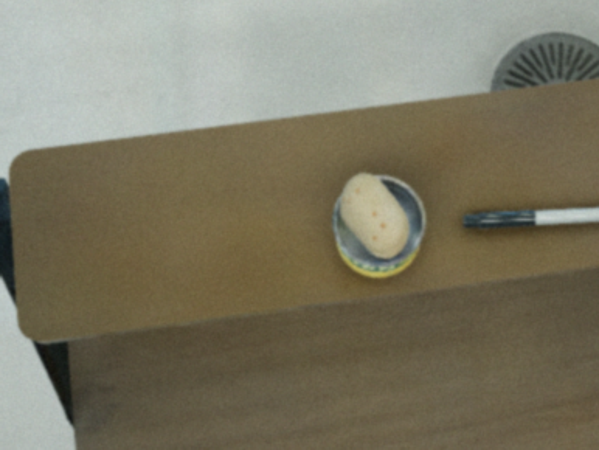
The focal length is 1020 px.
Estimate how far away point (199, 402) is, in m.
0.870
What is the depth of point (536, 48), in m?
1.704
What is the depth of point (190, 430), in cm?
86.4
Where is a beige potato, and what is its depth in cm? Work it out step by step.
Position in the image: (365, 219)
Opposite edges: (346, 184), (403, 247)
Size in pixels = √((403 − 346)² + (247 − 184)²) = 85 px
Actual size ≈ 5.8 cm
Depth = focal length × actual size / size in pixels = 1020 × 5.8 / 85 = 69.6 cm
